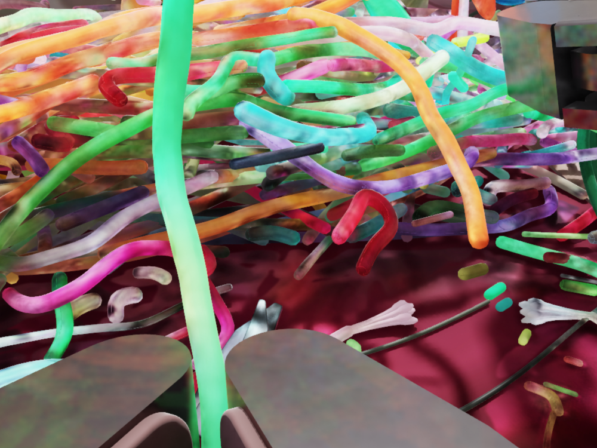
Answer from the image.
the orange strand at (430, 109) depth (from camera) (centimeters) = 23.8
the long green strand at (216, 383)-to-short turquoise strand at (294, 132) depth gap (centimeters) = 9.3
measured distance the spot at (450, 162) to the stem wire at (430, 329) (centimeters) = 7.1
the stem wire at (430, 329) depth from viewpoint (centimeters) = 25.8
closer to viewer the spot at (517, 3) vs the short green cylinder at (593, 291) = short green cylinder at (593, 291)
